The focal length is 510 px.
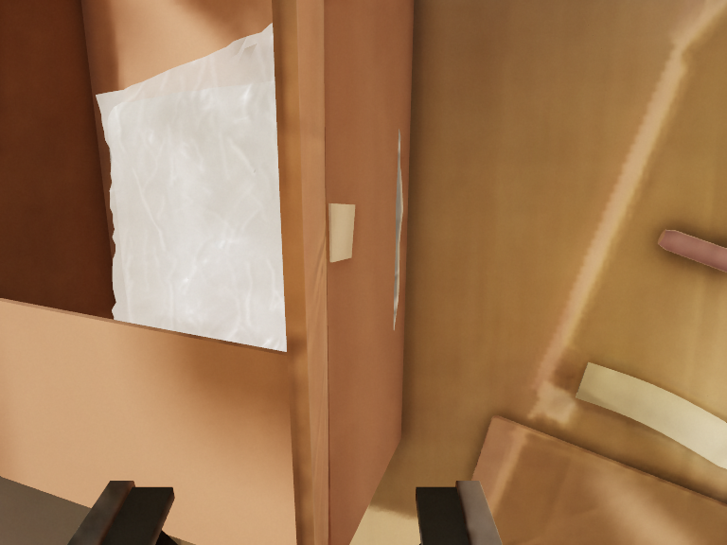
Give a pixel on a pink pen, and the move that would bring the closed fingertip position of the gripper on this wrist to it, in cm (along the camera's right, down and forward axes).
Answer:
(718, 254), offset (15.4, -5.5, 10.2)

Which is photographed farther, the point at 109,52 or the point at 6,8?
the point at 109,52

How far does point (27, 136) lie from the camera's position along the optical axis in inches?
10.14

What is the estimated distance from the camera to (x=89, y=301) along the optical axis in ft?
0.996

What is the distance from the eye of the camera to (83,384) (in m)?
0.210

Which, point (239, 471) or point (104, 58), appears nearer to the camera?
point (239, 471)

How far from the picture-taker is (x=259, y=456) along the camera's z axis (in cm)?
18.7

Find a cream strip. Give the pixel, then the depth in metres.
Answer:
[625,391], 0.233 metres

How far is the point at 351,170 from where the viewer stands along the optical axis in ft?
0.560

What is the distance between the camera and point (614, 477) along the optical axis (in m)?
0.242

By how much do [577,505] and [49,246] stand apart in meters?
0.306

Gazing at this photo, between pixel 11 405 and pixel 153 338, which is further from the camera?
pixel 11 405

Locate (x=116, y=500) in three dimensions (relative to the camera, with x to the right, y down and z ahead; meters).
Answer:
(-0.044, 0.040, 0.090)

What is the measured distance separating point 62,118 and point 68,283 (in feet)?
0.298

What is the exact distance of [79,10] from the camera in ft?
0.911

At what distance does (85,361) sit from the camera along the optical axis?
20.7 centimetres

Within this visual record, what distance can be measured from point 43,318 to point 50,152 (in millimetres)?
108

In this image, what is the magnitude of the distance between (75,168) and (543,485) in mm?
303

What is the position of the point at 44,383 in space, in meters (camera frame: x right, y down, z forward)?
(-0.138, 0.048, 0.219)
